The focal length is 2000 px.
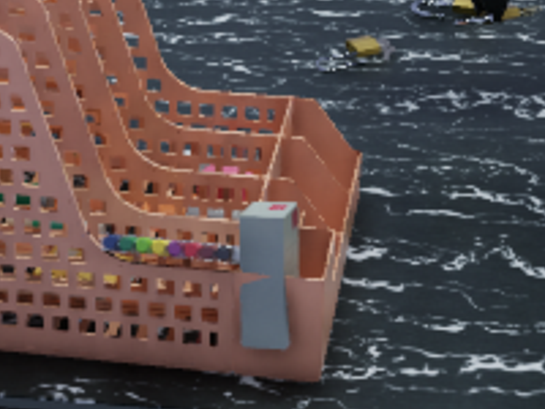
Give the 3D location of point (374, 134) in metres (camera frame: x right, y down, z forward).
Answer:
(0.098, -0.067, 1.939)

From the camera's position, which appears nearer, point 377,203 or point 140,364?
point 140,364

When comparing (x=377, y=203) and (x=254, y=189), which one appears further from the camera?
(x=377, y=203)

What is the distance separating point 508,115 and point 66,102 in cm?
58.6

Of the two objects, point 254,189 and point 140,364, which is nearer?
point 140,364

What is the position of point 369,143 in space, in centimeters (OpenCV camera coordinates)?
(9.2, -5.8, 192.3)

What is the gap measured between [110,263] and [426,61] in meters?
0.679

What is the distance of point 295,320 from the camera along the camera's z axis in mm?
1516

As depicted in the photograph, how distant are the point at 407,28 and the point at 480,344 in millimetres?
655

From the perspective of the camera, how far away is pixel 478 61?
2105 mm

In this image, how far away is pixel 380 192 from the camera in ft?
6.008

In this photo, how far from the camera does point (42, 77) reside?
1.542 m

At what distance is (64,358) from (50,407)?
0.192 feet

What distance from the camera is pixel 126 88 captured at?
171.6 centimetres

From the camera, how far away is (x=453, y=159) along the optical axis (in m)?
1.896

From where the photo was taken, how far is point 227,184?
165.4 cm

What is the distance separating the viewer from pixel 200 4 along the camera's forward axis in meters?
2.230
